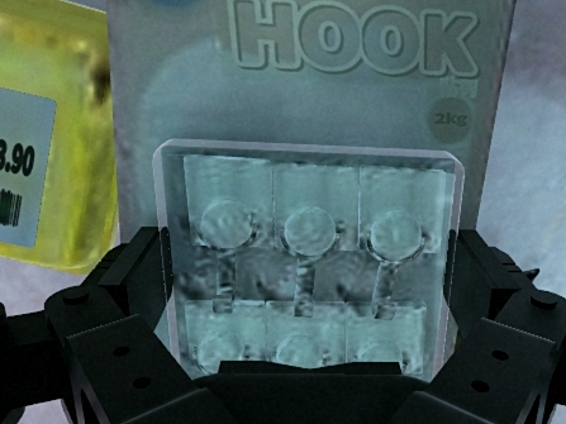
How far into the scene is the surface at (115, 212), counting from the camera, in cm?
Around 17.5 cm
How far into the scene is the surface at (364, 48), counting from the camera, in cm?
Around 13.0 cm
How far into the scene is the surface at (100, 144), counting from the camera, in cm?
Around 15.8 cm
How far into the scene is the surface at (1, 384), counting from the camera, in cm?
Around 10.2 cm
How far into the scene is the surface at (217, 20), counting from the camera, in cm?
Around 12.9 cm
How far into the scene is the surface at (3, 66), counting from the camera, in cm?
Around 14.8 cm
